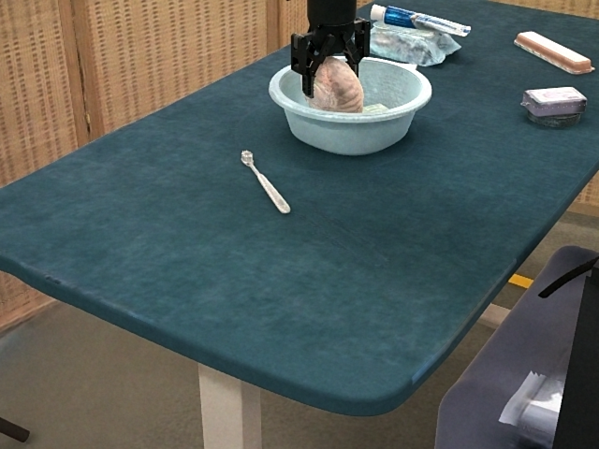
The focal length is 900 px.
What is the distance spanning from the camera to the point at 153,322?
104.6cm

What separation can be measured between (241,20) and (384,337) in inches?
55.53

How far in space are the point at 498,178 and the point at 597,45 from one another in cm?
66.6

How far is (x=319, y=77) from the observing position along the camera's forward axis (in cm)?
138.5

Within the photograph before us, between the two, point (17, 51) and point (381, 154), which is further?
point (17, 51)

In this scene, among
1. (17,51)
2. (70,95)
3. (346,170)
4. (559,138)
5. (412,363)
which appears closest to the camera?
(412,363)

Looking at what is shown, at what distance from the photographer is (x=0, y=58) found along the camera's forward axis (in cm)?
197.7

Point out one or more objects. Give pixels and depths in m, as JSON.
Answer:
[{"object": "white toothbrush", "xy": [270, 193], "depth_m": 1.297}, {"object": "dark disc", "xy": [564, 119], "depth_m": 1.501}, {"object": "pale purple small box", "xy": [555, 100], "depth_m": 1.499}, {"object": "pink long case", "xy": [549, 50], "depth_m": 1.770}, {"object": "light blue wet wipes pack", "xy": [422, 51], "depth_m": 1.748}]

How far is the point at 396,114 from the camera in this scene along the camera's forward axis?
1.35m

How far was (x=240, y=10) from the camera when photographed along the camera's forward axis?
7.354ft

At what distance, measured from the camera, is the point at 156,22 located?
2.17 metres

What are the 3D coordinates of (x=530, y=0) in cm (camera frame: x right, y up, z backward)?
(62.3, 60.5, -243.1)

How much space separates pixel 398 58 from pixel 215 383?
78.9 centimetres

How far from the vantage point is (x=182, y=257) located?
1164 mm

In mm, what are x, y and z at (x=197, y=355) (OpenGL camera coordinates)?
(-116, -149, -1020)

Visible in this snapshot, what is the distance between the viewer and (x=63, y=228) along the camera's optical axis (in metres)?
1.23

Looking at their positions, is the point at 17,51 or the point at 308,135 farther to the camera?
the point at 17,51

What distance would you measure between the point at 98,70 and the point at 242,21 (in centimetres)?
38.0
